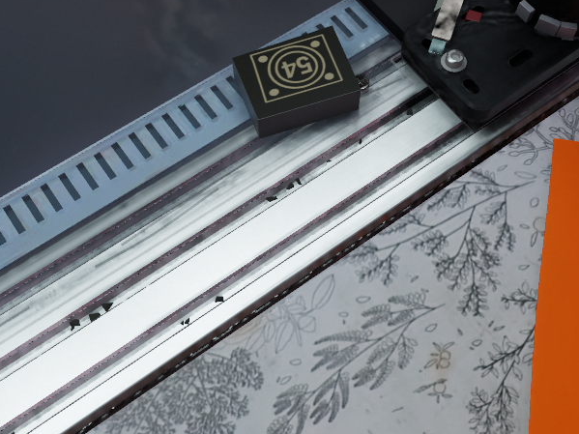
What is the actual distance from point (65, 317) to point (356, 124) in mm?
188

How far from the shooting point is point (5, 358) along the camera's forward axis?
359 millimetres

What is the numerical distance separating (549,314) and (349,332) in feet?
0.337

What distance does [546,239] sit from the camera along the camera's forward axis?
0.387m

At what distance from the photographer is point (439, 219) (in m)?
0.394

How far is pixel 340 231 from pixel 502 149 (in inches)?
4.26

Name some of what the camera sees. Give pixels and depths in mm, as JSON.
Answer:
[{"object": "small black box", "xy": [274, 75], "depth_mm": 402}]

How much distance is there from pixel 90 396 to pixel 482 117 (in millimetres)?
252

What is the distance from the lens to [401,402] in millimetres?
352

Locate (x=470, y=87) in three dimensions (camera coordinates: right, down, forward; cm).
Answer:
(10.2, -7.3, 40.9)

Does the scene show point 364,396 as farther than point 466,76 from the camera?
No

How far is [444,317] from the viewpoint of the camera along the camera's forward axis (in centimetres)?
37.0

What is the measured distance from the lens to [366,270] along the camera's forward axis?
382mm

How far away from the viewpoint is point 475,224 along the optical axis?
39.3cm

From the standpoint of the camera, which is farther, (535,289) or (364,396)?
(535,289)

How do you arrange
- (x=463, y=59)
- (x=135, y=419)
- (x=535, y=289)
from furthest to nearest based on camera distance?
(x=463, y=59) → (x=535, y=289) → (x=135, y=419)

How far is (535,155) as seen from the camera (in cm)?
41.1

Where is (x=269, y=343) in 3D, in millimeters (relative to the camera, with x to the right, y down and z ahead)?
(-10, 64, 365)
